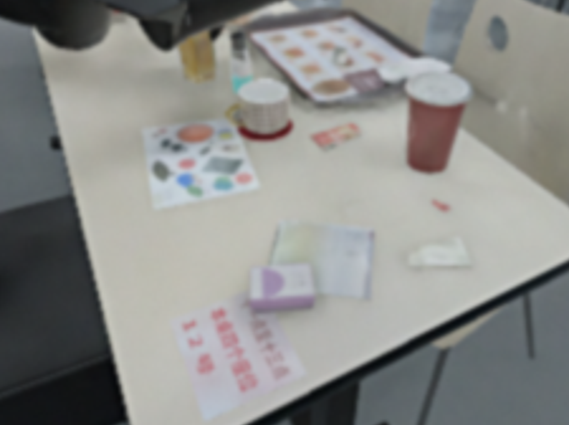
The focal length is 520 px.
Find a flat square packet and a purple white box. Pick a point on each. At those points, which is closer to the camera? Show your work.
Flat square packet: at (335, 264), depth ≈ 60.5 cm
Purple white box: at (294, 287), depth ≈ 54.7 cm
Compare the depths: 54.7 < 60.5
Answer: purple white box
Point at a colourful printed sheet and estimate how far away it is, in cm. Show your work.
Location: (190, 175)
Opposite edges: (149, 169), (244, 150)
Size in the image = √((244 - 149)² + (169 - 150)²) = 97 px
Physical size ≈ 14.2 cm
Depth = focal length · physical size / size in the image = 520 · 14.2 / 97 = 76.1 cm
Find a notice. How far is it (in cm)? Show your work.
Location: (249, 365)
Opposite edges: (187, 371), (283, 327)
Size in the image = √((283 - 187)² + (371 - 327)²) = 106 px
Physical size ≈ 10.2 cm
Depth = focal length · physical size / size in the image = 520 · 10.2 / 106 = 50.0 cm
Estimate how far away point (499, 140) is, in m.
1.177
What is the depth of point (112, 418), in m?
1.096
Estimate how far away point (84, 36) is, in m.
0.517
